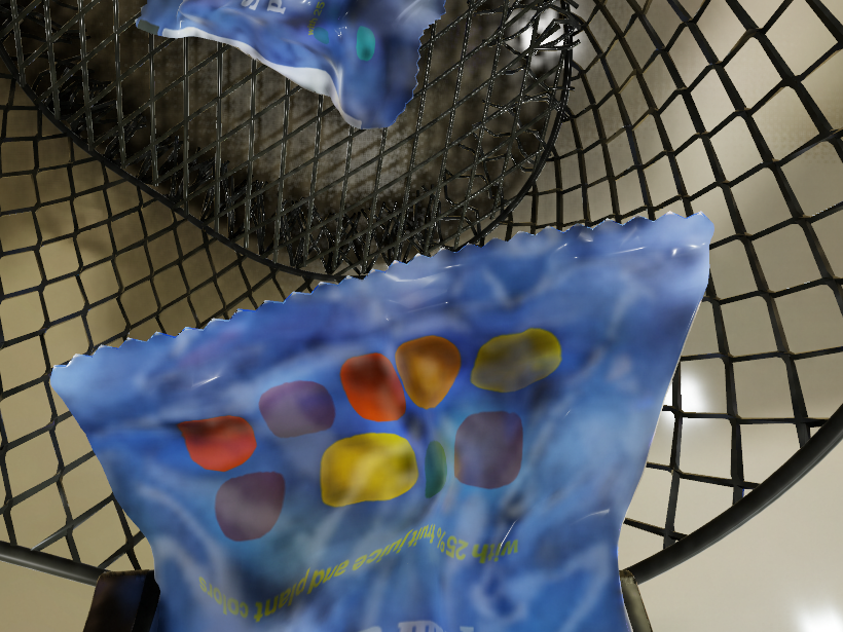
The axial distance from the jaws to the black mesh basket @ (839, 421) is 1 in.
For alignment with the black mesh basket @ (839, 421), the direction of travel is right.
